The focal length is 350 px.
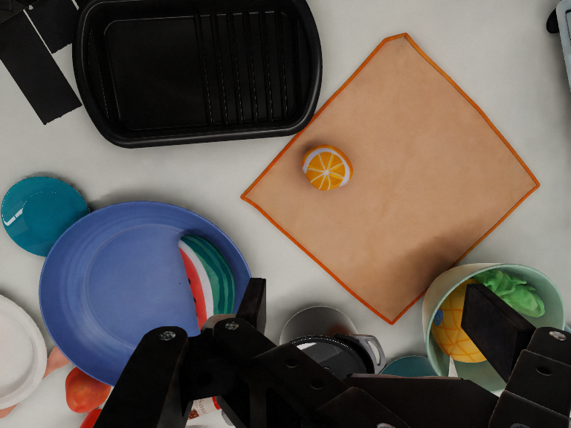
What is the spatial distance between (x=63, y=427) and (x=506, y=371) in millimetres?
588

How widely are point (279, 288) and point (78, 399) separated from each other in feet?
0.905

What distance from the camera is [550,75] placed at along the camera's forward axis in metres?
0.431

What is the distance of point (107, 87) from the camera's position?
15.03 inches

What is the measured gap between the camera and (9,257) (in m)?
0.430

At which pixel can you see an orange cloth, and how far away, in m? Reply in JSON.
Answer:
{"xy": [418, 203], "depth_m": 0.454}

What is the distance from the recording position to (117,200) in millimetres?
425

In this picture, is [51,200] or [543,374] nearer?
[543,374]

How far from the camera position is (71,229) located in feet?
1.288

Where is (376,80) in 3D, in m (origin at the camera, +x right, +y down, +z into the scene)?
(0.107, -0.157, 0.414)

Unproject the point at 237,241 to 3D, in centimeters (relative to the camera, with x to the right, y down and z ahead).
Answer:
(-6.1, 3.5, 44.9)

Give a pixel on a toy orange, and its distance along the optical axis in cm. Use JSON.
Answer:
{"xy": [329, 159], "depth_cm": 38.2}

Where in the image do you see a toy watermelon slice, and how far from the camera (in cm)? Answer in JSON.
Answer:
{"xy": [196, 250], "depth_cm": 40.5}

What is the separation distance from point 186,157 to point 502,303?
14.28 inches

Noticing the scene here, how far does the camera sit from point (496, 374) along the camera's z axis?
0.441 metres

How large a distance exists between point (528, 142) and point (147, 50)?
0.472 m

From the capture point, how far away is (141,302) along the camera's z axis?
45.2 cm

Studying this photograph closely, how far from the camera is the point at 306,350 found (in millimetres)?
392

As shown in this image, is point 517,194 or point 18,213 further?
point 517,194
